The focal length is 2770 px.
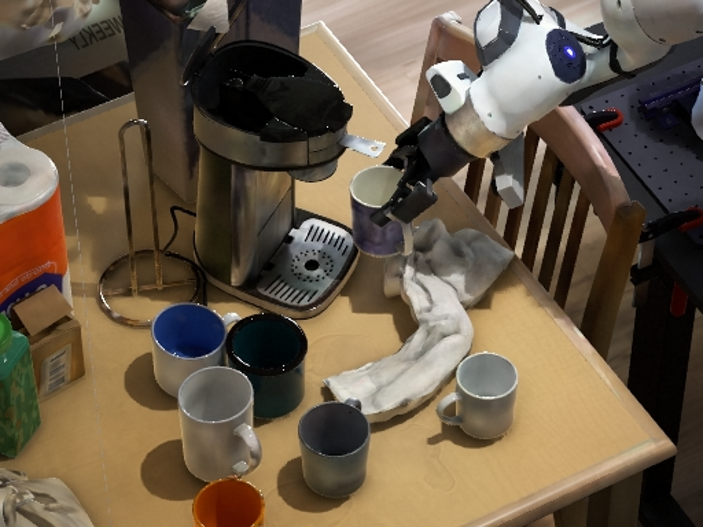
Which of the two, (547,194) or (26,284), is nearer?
(26,284)

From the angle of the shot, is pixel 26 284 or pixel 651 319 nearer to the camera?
pixel 26 284

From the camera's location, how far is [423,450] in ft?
11.350

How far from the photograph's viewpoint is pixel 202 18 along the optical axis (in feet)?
11.096

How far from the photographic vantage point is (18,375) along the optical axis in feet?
11.067

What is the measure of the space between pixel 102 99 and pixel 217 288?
72.3 cm

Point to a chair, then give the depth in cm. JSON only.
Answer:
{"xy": [589, 164], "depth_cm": 367.8}

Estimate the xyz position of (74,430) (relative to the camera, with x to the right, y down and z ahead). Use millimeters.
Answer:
(-347, 209, 3482)

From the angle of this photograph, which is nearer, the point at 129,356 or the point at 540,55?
the point at 540,55

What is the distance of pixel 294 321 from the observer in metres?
3.484

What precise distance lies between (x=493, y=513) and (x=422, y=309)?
29.8 cm

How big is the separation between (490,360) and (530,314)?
0.551 ft

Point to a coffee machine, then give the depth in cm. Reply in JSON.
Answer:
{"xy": [253, 154], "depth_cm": 342.6}

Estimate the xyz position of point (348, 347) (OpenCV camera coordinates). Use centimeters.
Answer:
(-0.4, 10.9, 357.5)

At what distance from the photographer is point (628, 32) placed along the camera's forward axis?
3.253 metres

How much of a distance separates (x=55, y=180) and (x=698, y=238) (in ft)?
2.887

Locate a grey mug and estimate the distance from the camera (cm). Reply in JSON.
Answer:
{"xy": [332, 457], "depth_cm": 334.1}

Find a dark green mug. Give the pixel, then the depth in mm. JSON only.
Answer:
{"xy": [273, 382], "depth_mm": 3436}

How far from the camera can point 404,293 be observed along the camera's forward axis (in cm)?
356.7

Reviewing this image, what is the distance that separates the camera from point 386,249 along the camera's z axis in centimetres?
357.0

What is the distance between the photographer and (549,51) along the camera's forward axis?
334.6 cm
